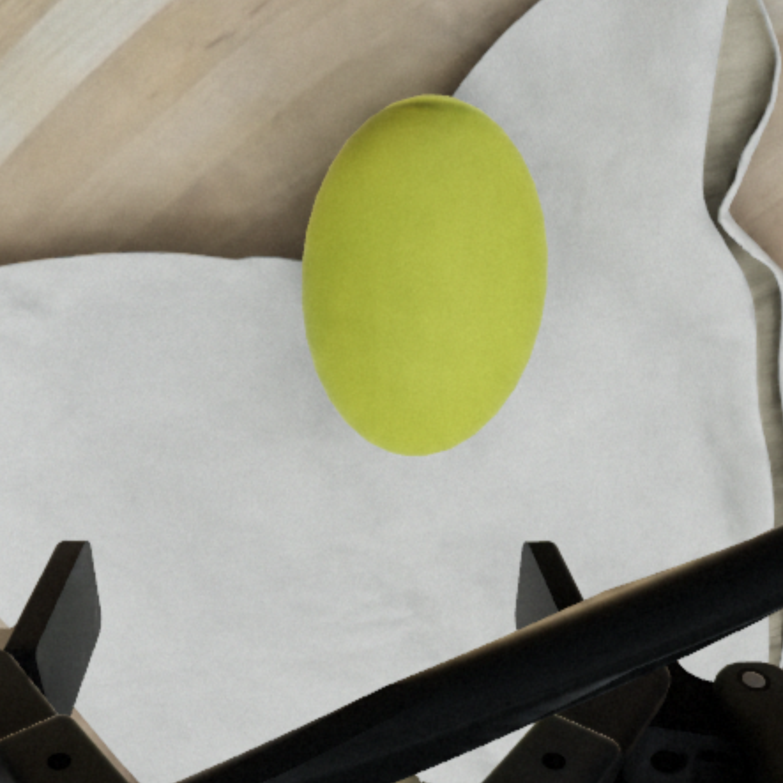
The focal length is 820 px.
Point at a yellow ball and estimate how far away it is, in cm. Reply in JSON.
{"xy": [439, 336], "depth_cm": 20.7}
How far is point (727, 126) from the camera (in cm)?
23.5
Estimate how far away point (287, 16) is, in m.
0.241
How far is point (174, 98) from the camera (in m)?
0.255
